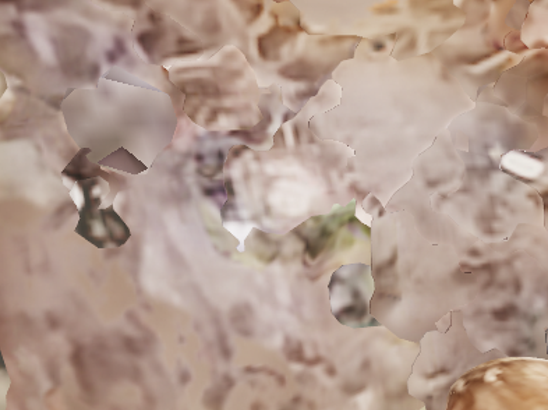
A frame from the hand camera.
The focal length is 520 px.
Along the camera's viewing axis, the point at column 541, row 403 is 4.6 in out.
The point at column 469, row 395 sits 5.0 in from the camera.
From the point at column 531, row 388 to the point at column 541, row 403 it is 0.2 in.
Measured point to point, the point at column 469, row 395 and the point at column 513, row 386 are 0.4 in apart.
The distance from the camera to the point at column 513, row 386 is 4.9 in.
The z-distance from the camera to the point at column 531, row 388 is 4.8 in.
